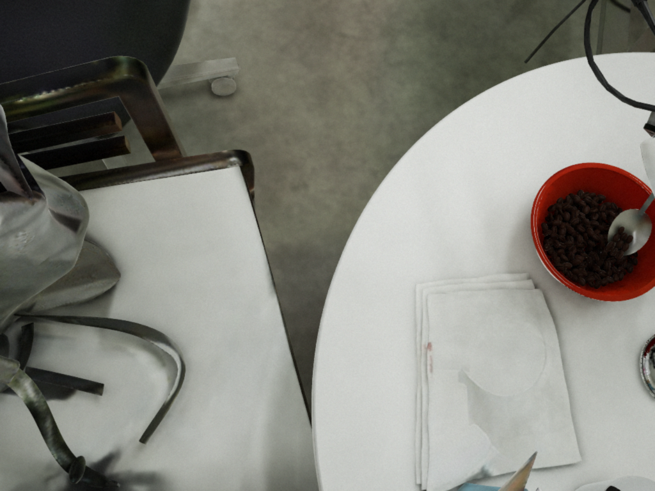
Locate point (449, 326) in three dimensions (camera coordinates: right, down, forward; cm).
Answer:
(13.5, 9.0, 79.3)

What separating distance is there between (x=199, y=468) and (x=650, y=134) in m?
0.631

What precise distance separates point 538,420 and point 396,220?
0.890 feet

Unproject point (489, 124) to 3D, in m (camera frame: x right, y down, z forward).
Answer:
(0.200, -0.150, 0.885)

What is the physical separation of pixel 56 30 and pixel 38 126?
17.1 cm

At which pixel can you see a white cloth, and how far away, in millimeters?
[486, 370], 782 millimeters

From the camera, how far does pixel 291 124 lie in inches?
66.20

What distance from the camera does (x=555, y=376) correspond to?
787 millimetres

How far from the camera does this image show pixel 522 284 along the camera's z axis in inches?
32.20

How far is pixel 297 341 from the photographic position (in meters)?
1.533

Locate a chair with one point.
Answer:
(75, 80)

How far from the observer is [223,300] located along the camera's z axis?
94.6 cm

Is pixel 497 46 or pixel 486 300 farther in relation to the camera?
pixel 497 46

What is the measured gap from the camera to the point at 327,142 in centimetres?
167.7

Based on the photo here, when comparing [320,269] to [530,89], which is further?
[320,269]

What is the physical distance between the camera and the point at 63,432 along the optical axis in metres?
0.902

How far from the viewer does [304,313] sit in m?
1.552

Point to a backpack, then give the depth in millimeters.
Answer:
(39,241), 727 millimeters

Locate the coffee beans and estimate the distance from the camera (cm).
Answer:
[558,240], 82.4 cm

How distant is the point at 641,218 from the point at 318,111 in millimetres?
1024

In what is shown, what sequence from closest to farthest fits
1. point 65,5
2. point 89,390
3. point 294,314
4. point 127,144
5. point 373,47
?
point 89,390 → point 127,144 → point 65,5 → point 294,314 → point 373,47
